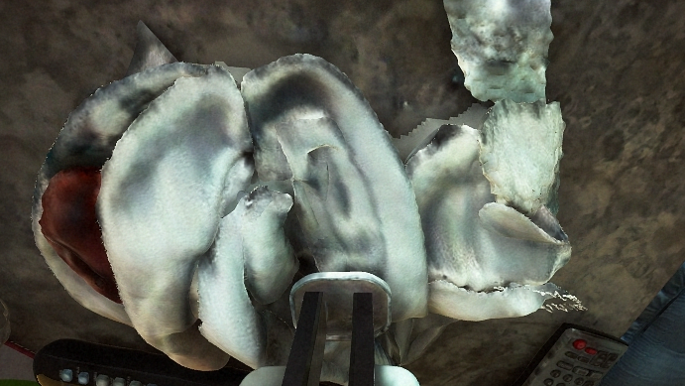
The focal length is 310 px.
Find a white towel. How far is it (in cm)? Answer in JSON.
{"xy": [221, 221], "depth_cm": 12.0}
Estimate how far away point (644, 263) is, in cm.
20.6
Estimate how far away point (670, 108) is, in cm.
16.4
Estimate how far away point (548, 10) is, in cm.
13.5
